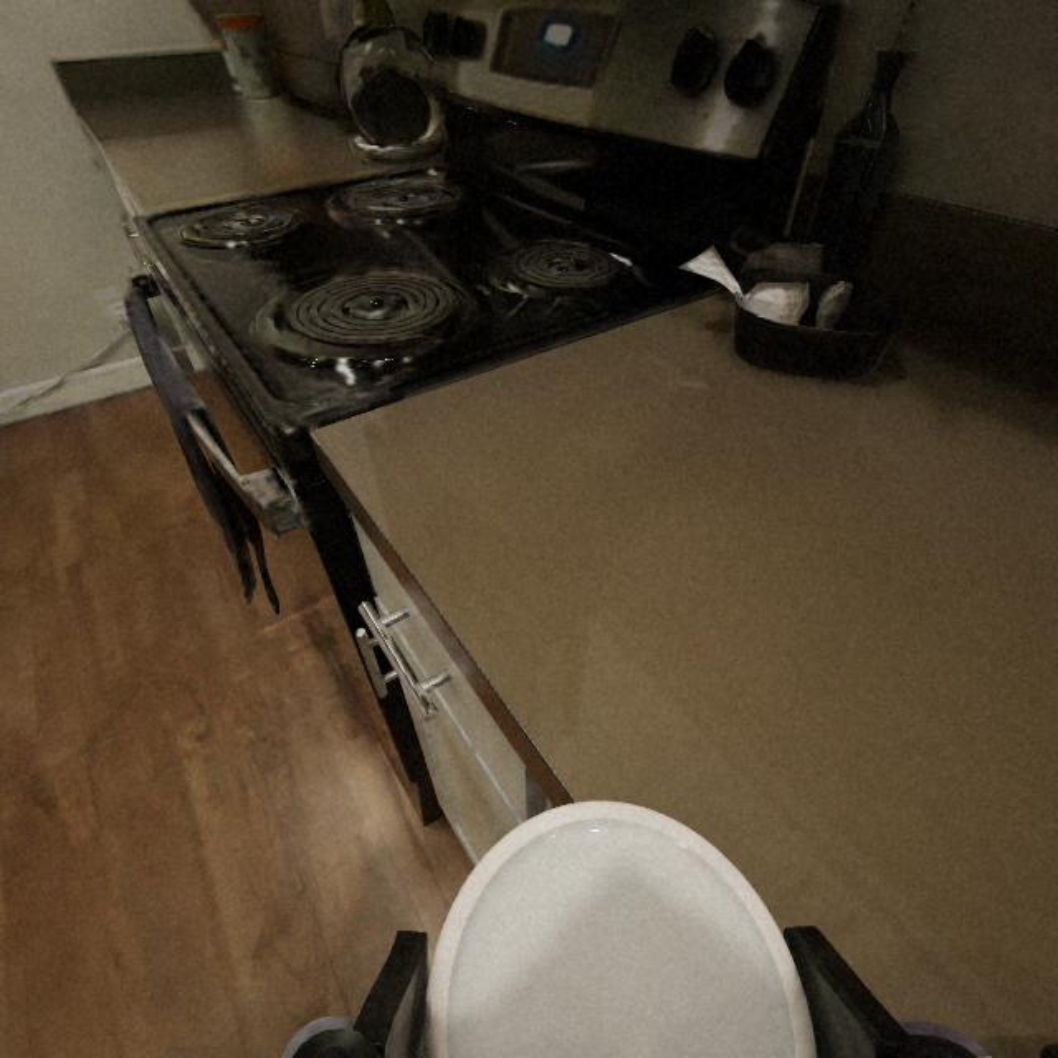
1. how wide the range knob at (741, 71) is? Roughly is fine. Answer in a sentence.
The width of the range knob at (741, 71) is 5 centimetres.
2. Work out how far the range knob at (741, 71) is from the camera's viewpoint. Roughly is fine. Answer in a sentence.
Measured from the camera, the range knob at (741, 71) is 58 centimetres away.
